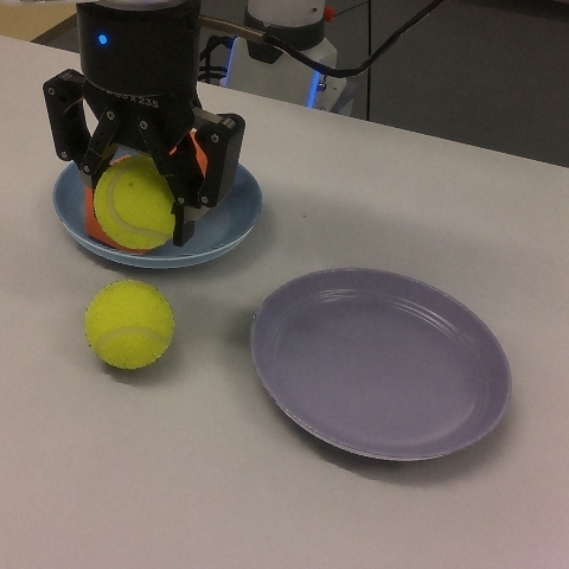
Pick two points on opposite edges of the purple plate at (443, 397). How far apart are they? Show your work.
Physical size ≈ 19.8 cm
Edges: (252, 322), (508, 407)
Size in pixels = sqrt((508 - 252)^2 + (407 - 322)^2) = 270 px
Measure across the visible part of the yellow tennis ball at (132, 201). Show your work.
Physical size ≈ 6.4 cm
Edges: (113, 164), (155, 247)
Size in pixels = sqrt((155 - 113)^2 + (247 - 164)^2) = 93 px
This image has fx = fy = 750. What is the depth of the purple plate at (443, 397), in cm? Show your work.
Distance = focal length * physical size / size in pixels = 750 * 19.8 / 270 = 55.0 cm
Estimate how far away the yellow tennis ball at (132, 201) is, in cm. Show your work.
Distance = focal length * physical size / size in pixels = 750 * 6.4 / 93 = 51.6 cm
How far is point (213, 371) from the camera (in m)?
0.589
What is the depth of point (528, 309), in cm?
66.8
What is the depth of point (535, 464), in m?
0.540
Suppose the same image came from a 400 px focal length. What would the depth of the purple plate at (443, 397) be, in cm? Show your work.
Distance = focal length * physical size / size in pixels = 400 * 19.8 / 270 = 29.3 cm
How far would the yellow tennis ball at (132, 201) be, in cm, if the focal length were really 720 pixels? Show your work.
Distance = focal length * physical size / size in pixels = 720 * 6.4 / 93 = 49.5 cm
